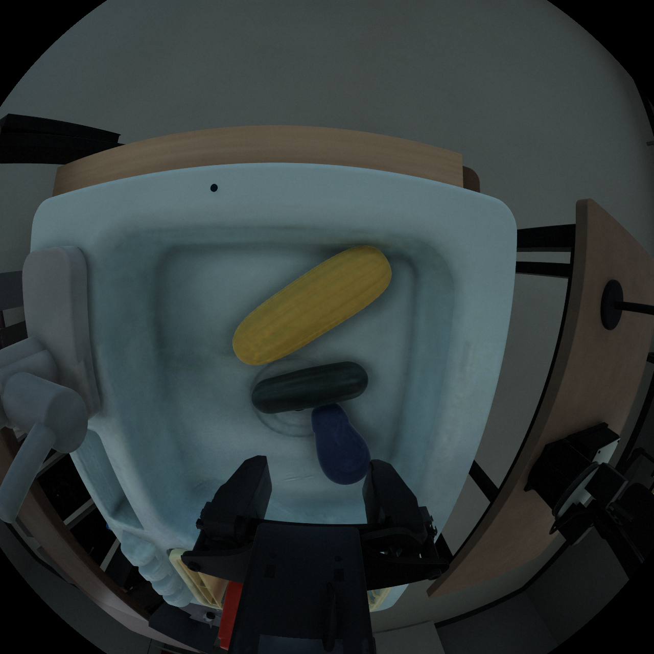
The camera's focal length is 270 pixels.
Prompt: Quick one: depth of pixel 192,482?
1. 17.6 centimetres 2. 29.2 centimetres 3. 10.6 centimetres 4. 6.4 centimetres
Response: 1. 17.6 centimetres

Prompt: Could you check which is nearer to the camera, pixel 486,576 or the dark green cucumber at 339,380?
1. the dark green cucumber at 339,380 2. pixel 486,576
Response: 1. the dark green cucumber at 339,380

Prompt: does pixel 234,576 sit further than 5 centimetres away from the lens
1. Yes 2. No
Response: 1. Yes

